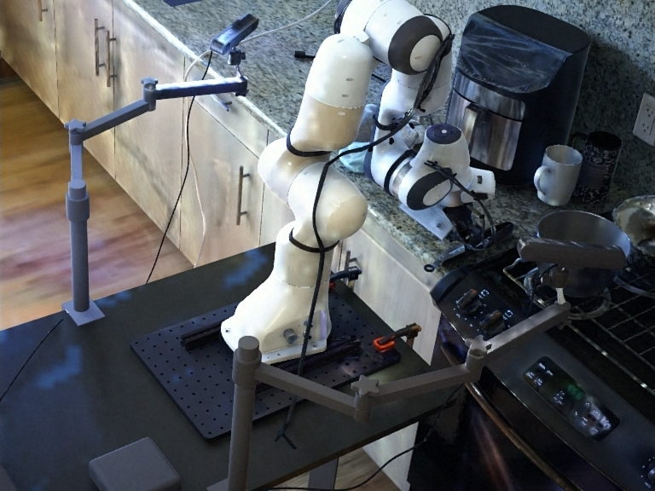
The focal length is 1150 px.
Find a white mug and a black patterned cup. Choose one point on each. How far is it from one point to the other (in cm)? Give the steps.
White mug: pixel (554, 181), depth ~ 269.8 cm
Black patterned cup: pixel (596, 190), depth ~ 274.2 cm
Difference in the image plane ~ 11.0 cm
Depth difference = 274.2 - 269.8 = 4.4 cm
Straight-line distance = sqrt(difference in the image plane**2 + depth difference**2) = sqrt(11.0**2 + 4.4**2) = 11.8 cm
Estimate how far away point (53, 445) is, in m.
2.050
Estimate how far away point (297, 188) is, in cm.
207.2
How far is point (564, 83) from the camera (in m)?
2.657
